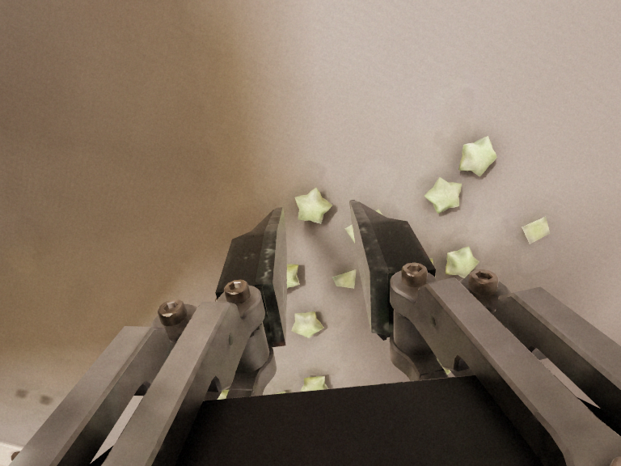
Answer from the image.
The spot at pixel (594, 117) lies at roughly 14.5 cm from the camera.
The range from the camera to the spot at pixel (31, 417) is 20.1 cm.
The distance from the paper star at (312, 205) to the paper offcut at (338, 279) is 4.1 cm.
Along the camera's viewing axis, the spot at pixel (85, 47) is 13.2 cm out.
The z-distance from the camera to the paper offcut at (338, 279) is 16.8 cm.
From the lens, the paper star at (312, 205) is about 14.7 cm away.
Depth-wise, of the spot at pixel (59, 220) and the spot at pixel (97, 16), the nearer is the spot at pixel (97, 16).
From the lens, the spot at pixel (411, 158) is about 15.0 cm away.
